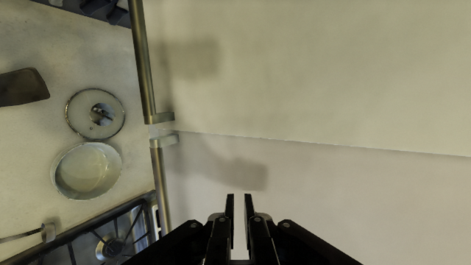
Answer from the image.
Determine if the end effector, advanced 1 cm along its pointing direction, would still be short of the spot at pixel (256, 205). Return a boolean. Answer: true
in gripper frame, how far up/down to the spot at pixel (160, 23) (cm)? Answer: You'd move 18.5 cm up.
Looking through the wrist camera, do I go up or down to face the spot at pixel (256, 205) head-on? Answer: Down, toward the spot at pixel (256, 205).
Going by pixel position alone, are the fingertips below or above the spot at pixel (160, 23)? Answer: In the picture, the fingertips are below the spot at pixel (160, 23).
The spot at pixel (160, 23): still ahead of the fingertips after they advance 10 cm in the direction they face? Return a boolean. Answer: false
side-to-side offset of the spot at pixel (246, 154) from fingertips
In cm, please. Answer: Approximately 0.8 cm right.
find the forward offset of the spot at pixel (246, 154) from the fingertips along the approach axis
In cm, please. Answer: 3.2 cm in the pointing direction.
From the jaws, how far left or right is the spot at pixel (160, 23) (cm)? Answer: From here, 9.2 cm left.
